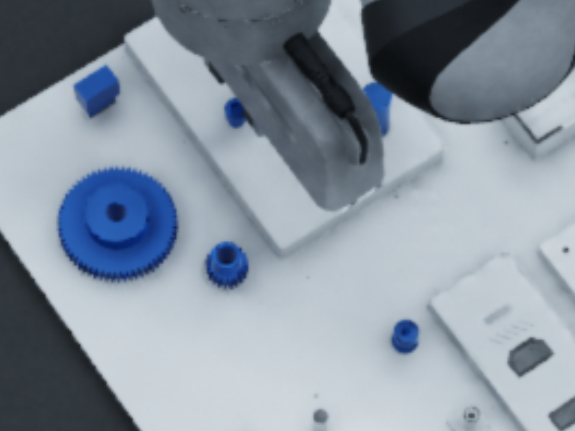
- the wide blue plug at 94,96 z distance from camera: 143 centimeters
- the large blue disc gear at 79,210 camera range: 142 centimeters
- lens-to-spot at pixel 107,386 distance: 140 centimeters
- the spot at pixel 536,299 depth (from camera): 140 centimeters
